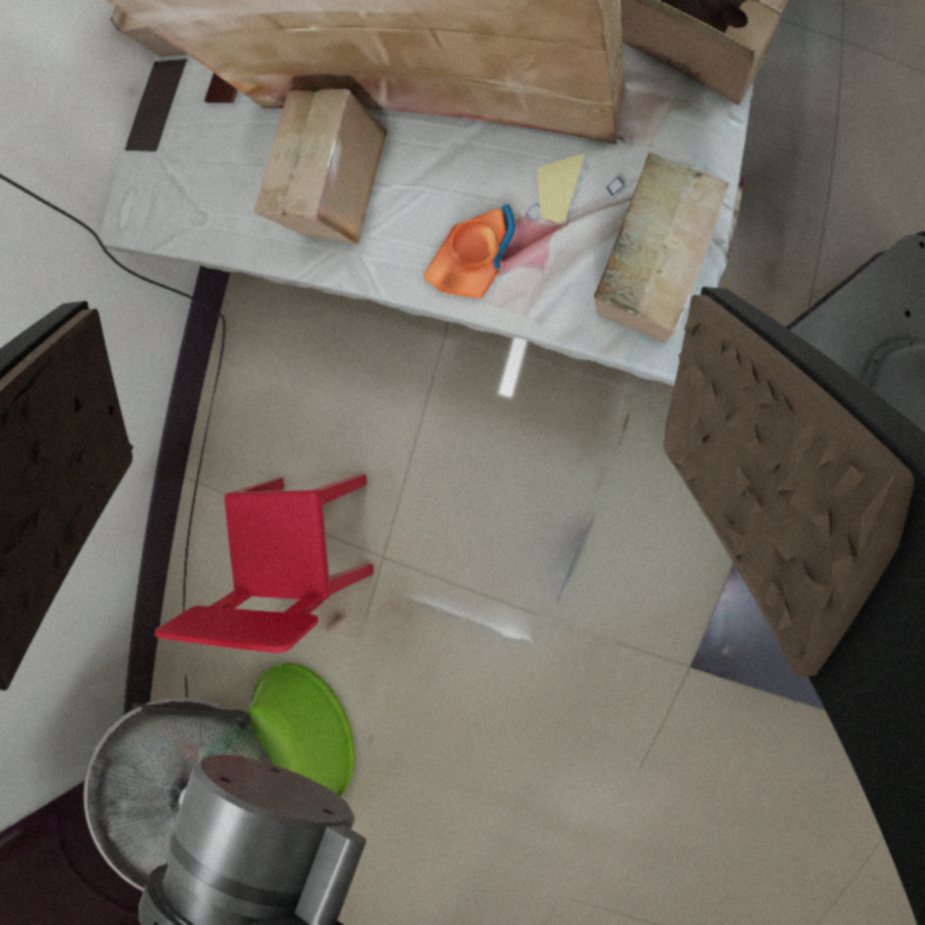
Please find the distance between point 280,795 and the gripper's fingertips.
=> 17 cm
